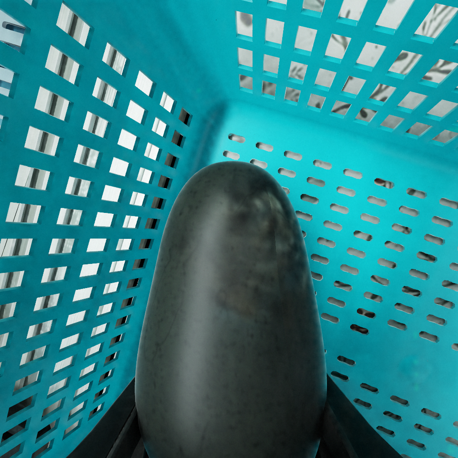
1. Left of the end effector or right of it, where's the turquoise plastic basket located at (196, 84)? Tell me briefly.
Easy: left.
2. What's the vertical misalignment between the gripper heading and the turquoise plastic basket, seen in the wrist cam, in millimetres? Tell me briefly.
A correction of 99 mm up.
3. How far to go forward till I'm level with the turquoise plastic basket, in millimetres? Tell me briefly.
About 67 mm.
